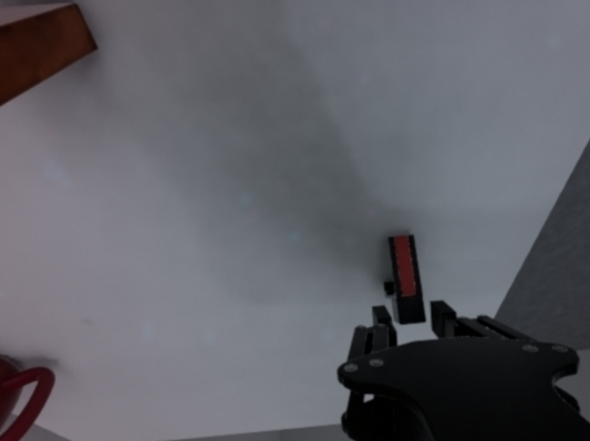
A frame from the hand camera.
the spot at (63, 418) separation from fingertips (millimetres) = 420
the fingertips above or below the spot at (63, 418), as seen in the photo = above
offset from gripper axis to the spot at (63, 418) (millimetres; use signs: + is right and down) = -343, 180
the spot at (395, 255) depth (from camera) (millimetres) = 195
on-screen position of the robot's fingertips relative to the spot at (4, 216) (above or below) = below
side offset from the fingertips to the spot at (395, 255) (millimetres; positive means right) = -6
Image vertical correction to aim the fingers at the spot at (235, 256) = up
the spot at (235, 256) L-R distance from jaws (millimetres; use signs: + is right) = -107
